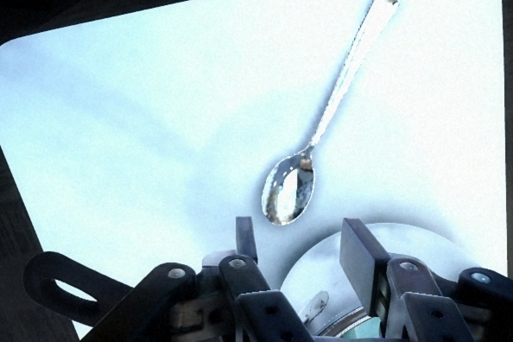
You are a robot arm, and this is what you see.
Would the tool's pointing direction hit within 10 millimeters of the silver spoon @ 294,196?
Answer:
No
Determine if the point at 308,328 is positioned left of the end effector.
Answer:
No
how about the point at 388,248, up or down from the tool axis in the gripper cam?
Answer:
Down
how far is the point at 388,248 off the gripper centerline, left or right? In mm, please.
Answer:
75 millimeters to the right
how far up or down should you move the gripper, in its own frame, to line up on the point at 308,328? In mm, please.
Answer:
83 millimeters down
